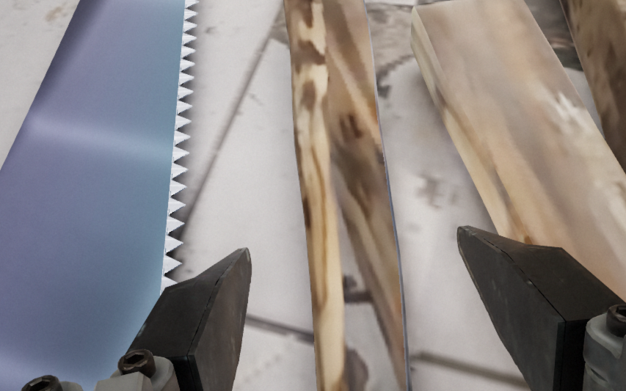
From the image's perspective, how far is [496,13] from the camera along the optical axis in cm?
18.0

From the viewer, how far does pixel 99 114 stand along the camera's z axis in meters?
0.205

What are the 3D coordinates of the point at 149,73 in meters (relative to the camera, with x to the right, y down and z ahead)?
(-0.071, -0.052, 0.214)

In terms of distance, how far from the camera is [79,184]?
18.7 centimetres

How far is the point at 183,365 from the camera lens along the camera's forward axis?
0.078m

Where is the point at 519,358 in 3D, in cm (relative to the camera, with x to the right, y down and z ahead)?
(4.1, 3.2, 9.4)

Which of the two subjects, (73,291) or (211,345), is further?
(73,291)

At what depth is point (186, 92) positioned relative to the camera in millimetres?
207

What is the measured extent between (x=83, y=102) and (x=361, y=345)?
15.9cm

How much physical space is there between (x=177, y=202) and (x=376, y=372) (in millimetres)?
98

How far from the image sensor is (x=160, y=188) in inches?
7.21

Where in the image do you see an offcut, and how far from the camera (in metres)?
[334, 119], 0.164 metres

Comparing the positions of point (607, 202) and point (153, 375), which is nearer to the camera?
point (153, 375)

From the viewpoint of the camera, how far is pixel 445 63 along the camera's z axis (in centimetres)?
17.2

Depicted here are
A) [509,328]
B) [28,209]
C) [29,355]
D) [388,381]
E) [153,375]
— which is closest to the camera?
[153,375]

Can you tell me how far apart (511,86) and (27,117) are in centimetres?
19.1

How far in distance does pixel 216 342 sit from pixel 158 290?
0.078 meters

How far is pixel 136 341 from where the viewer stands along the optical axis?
0.084 meters
